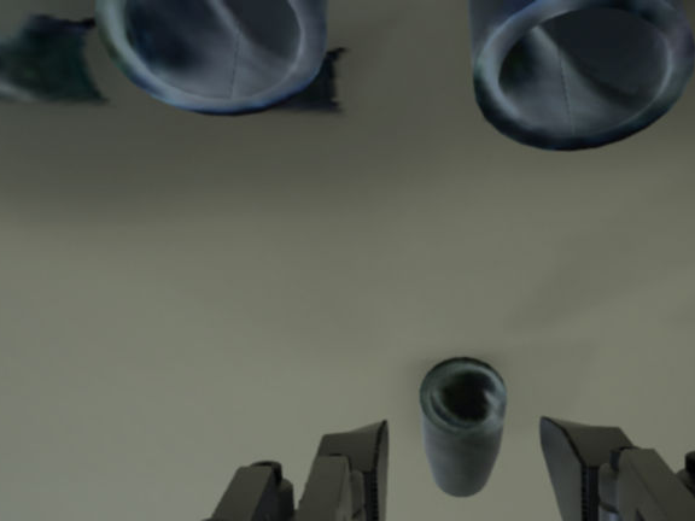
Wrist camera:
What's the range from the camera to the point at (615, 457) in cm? 16.2
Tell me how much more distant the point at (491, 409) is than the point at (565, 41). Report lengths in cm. 14.3
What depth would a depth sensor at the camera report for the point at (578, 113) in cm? 10.6
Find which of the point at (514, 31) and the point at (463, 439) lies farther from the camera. point at (463, 439)
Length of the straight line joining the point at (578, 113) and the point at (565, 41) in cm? 1.3
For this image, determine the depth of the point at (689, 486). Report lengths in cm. 15.5
